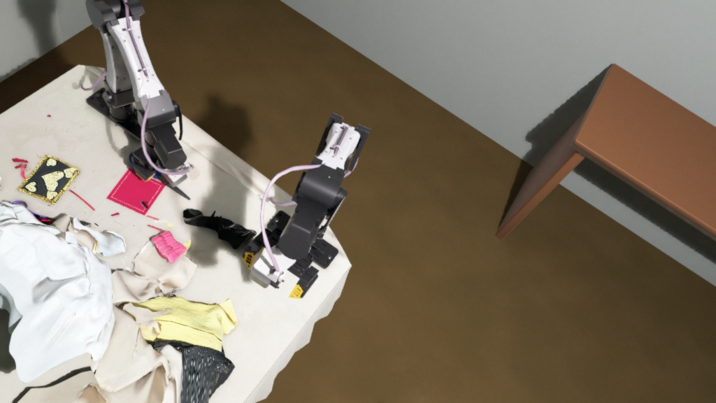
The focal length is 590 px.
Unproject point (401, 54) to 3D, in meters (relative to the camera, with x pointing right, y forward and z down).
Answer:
(0.217, 2.993, -0.740)

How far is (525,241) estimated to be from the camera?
2769 millimetres

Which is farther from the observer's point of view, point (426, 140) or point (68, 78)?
point (426, 140)

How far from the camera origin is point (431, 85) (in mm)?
3020

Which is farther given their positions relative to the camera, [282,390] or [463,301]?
[463,301]

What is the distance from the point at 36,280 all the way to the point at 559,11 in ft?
6.966

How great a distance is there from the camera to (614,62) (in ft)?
7.994

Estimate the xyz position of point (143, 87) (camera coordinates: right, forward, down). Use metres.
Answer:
(-0.481, 1.332, -0.257)

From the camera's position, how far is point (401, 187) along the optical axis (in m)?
2.740

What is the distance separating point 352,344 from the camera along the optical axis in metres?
2.286

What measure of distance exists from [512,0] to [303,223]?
185.2cm

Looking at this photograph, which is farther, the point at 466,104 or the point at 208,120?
the point at 466,104

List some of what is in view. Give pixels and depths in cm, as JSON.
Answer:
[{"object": "white garment", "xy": [66, 280], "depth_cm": 123.0}, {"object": "black fabric scrap", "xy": [231, 230], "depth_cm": 152.2}, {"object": "yellow fabric", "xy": [196, 330], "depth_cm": 133.3}, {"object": "black glitter fabric", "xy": [196, 380], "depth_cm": 127.3}, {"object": "white cloth", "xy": [109, 244], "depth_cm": 143.4}]

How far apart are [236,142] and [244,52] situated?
549mm

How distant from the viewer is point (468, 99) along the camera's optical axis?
2.959 meters

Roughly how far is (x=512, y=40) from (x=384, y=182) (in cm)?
84.2

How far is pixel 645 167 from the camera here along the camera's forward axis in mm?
2139

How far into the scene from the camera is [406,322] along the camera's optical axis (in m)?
2.395
